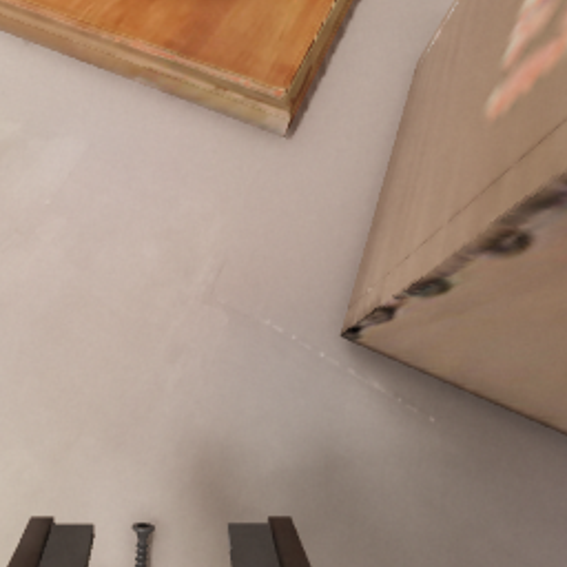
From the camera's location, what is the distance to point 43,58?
0.647 ft

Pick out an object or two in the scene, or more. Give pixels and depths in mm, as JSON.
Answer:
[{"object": "orange brown wooden board", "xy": [118, 14], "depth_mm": 189}]

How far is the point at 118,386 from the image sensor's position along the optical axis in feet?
0.52

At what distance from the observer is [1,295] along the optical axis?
155 millimetres

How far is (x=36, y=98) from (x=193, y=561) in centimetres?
21.2

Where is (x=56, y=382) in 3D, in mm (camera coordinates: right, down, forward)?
(-89, 35, 152)

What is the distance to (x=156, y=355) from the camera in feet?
0.54

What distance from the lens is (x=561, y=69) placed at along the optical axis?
3.70 inches

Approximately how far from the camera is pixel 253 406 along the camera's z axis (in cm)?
16.9

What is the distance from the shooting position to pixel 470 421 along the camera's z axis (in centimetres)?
18.8

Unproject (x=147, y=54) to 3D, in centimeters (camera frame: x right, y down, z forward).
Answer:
(-7.4, -11.9, 19.2)

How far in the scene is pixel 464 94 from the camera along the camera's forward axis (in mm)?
147
